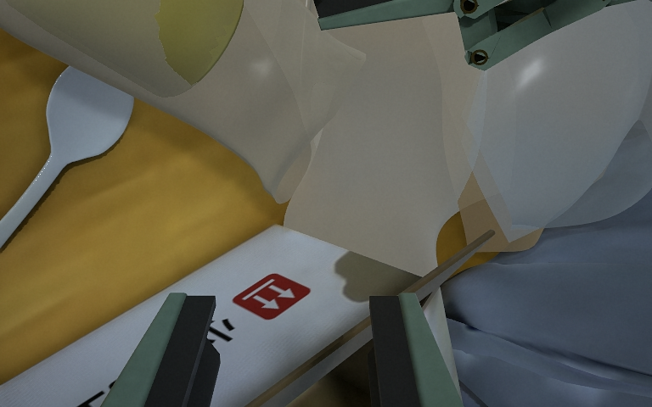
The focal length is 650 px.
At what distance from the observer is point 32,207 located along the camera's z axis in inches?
13.09

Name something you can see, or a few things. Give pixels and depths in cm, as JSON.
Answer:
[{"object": "white spoon", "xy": [75, 95], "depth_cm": 34.1}]

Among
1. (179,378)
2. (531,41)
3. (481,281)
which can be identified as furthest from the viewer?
(481,281)

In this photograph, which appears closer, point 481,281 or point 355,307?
point 355,307

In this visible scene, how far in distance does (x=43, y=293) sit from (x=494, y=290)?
312 mm

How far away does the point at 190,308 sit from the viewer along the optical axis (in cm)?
16.2

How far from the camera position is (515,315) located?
0.454m

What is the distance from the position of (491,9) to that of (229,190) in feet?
0.744

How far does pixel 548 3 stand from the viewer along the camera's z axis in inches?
9.67

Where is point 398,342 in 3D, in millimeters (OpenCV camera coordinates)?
(17, 32, 148)

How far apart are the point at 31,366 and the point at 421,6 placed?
11.03 inches

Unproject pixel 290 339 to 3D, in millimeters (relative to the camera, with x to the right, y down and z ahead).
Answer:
(-18, 68, 321)

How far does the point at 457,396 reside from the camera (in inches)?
5.12

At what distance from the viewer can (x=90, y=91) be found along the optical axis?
13.65 inches

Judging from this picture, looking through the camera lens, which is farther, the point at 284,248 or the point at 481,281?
the point at 481,281

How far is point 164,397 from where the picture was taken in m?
0.131

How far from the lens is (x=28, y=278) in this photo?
1.136 ft

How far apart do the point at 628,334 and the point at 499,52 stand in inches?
10.01
